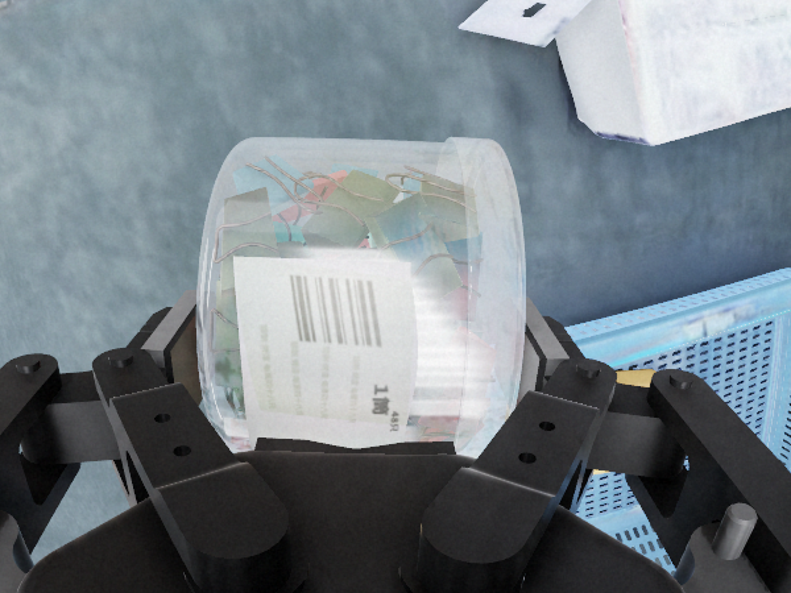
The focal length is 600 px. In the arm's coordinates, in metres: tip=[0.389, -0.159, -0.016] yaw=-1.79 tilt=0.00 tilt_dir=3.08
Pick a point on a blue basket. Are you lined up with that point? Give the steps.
Blue basket: at (736, 309)
Going straight down, the gripper lands at: (357, 320)
Error right in the image ~ 0.190 m
Error up in the image ~ -0.036 m
Image right, in the arm's axes = (cos(yaw), sin(yaw)) = (cos(-1.79), sin(-1.79)) = (-0.217, -0.976)
Image up, in the arm's axes = (-sin(yaw), cos(yaw)) = (0.976, -0.217)
Move = error right * image right + error up * image up = 0.190 * (-0.217, -0.976) + (-0.036) * (0.976, -0.217) = (-0.076, -0.178) m
Goal = tip + move = (0.389, -0.159) + (-0.076, -0.178) = (0.313, -0.337) m
Length of the move = sqrt((-0.076)**2 + (-0.178)**2) = 0.194 m
Lined up (within 0.02 m)? 0.194 >= 0.02, so no
